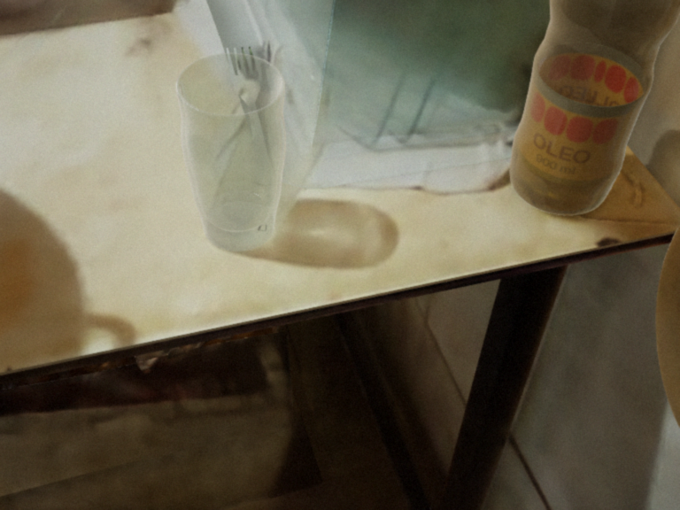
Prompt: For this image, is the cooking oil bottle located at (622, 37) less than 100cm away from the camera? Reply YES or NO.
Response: YES.

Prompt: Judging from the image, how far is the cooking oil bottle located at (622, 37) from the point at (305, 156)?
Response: 25.2cm.

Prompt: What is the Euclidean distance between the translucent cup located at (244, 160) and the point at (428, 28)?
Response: 19.5cm.

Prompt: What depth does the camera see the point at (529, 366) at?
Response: 92.2cm.

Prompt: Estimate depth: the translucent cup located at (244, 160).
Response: 53.0cm.

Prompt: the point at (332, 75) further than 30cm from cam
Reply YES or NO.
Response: YES.

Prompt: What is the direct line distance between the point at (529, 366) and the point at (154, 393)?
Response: 55.5cm.

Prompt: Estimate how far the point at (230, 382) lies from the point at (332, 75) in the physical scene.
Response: 70.1cm.

